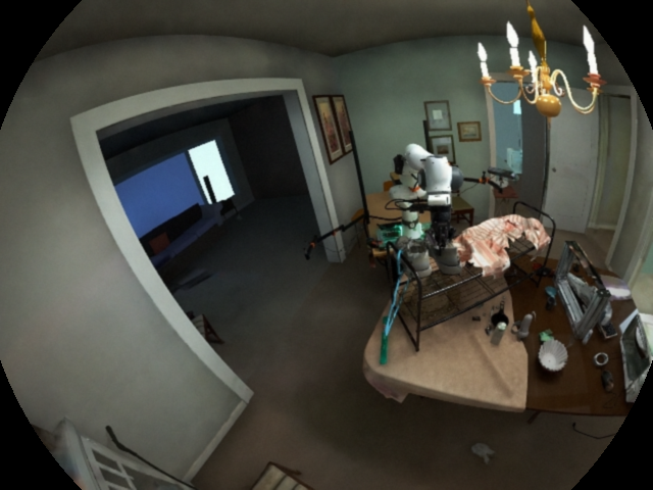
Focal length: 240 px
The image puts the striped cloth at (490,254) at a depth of 78.6 centimetres.
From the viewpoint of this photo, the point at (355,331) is 200.9 centimetres away.
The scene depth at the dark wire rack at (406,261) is 78.0 centimetres.
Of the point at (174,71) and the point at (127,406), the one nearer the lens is the point at (127,406).
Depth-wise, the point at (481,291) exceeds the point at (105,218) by 29.8 centimetres.
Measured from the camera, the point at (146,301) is 96.1 centimetres away.
